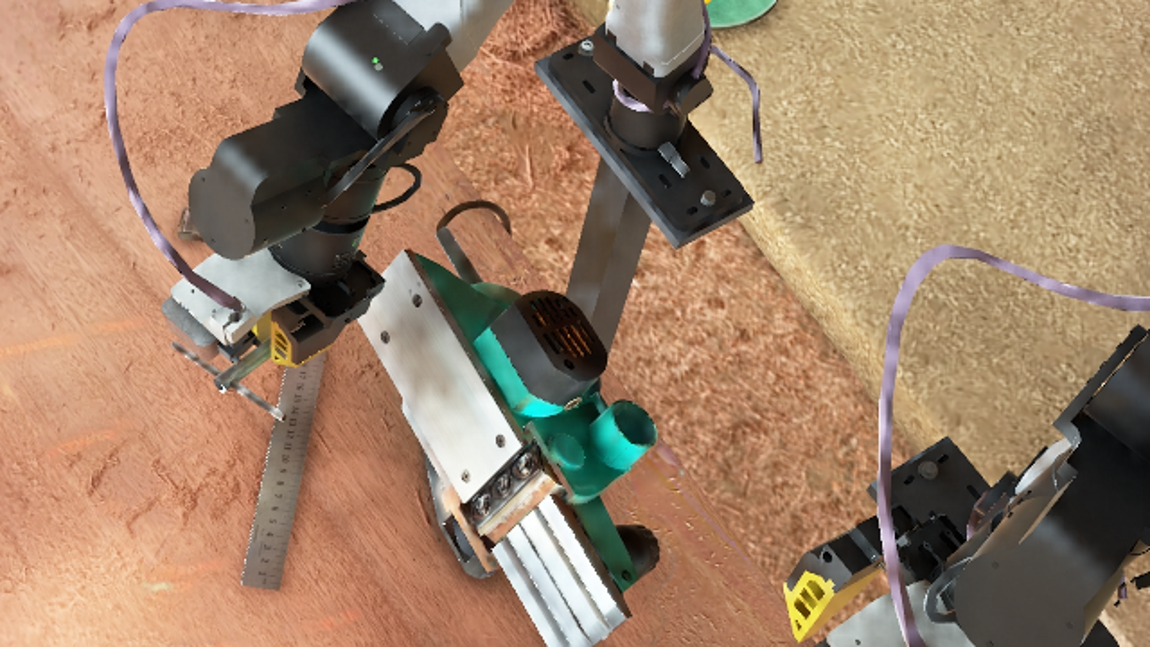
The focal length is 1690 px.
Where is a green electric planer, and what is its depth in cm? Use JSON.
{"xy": [518, 435], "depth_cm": 114.4}
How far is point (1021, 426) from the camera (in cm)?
204.7
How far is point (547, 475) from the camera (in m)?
1.134
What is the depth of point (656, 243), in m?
2.217
